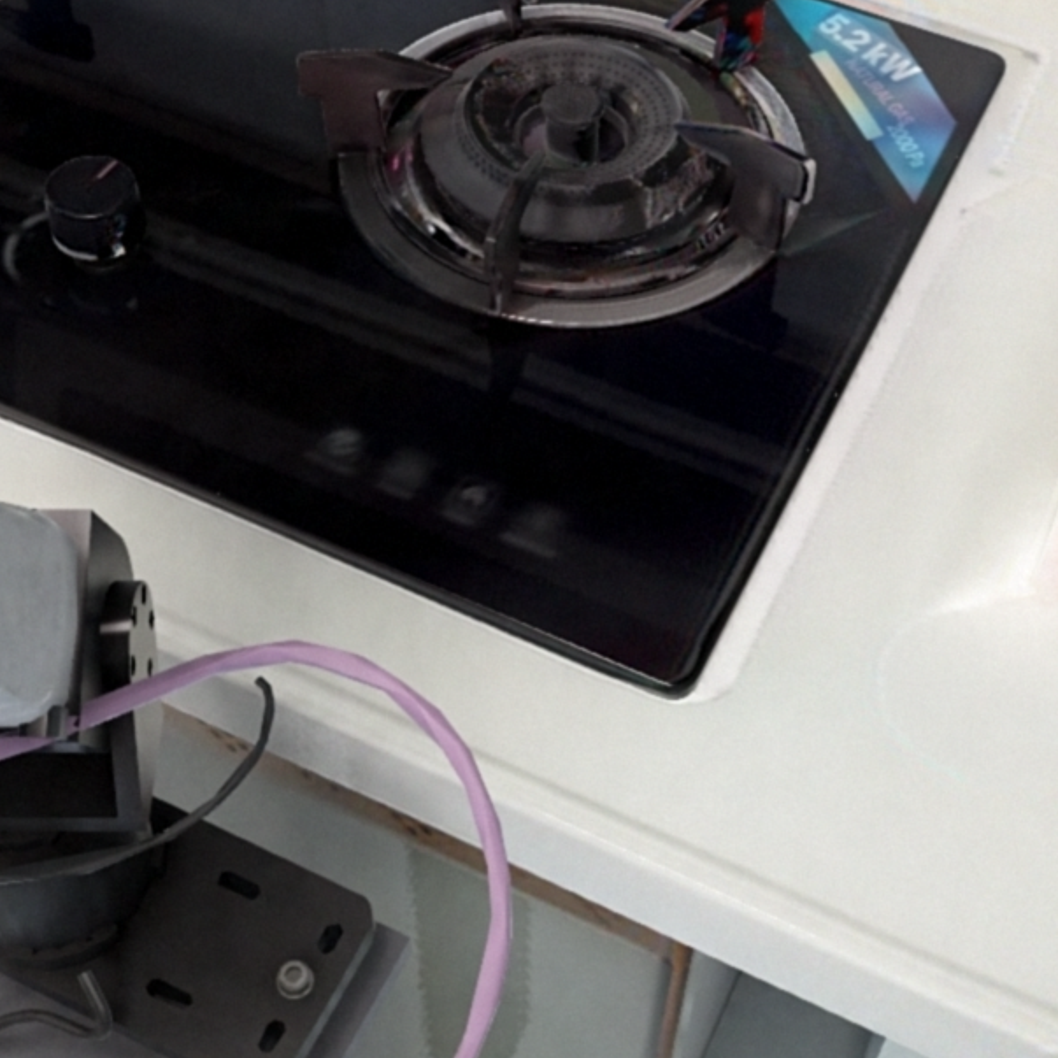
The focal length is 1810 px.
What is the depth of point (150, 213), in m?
0.813
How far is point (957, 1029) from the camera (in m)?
0.618
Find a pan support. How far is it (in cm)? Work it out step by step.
Position in the image: (348, 99)
Endpoints: (326, 139), (759, 57)
Apparent size = sqrt((759 - 326)^2 + (139 - 57)^2) = 441 px
Real size ≈ 21.4 cm
Distance = focal length * real size / apparent size = 1810 * 21.4 / 441 = 87.8 cm
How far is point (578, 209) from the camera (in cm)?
79.4
